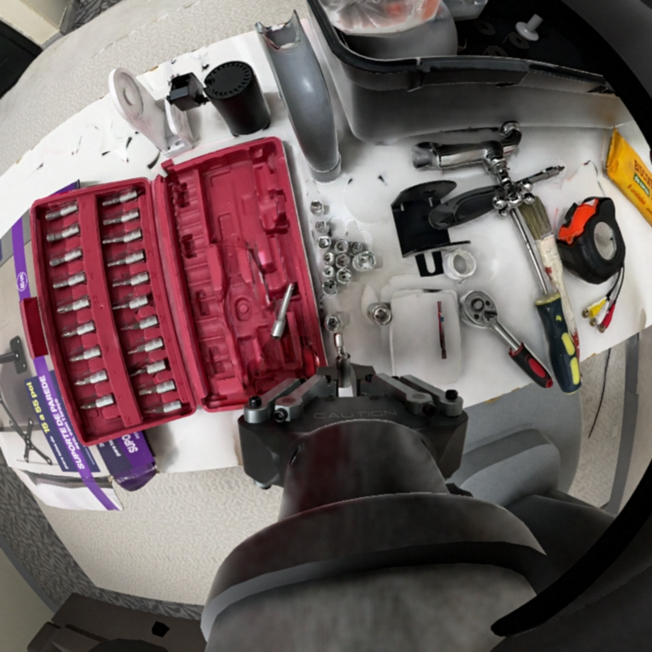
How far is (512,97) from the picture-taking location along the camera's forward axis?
17.5 centimetres

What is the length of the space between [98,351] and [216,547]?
3.384 ft

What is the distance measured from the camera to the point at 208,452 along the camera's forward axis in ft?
1.015

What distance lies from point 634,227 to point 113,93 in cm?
58.3

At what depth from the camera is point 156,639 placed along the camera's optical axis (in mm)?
836

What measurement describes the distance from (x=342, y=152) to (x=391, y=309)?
0.152m

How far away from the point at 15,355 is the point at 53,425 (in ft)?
0.288

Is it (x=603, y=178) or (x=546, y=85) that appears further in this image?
(x=603, y=178)

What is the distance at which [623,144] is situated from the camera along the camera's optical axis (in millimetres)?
231

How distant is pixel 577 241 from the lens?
0.760 feet

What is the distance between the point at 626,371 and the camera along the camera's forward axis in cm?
77.0

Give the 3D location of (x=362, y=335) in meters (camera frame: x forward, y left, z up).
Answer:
(0.290, -0.034, -0.009)

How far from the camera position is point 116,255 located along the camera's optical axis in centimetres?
25.2

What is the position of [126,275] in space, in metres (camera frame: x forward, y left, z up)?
(0.258, 0.187, 0.047)

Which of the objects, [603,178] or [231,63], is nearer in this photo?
[231,63]

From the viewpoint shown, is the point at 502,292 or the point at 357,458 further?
the point at 502,292

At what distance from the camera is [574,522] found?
0.907 ft
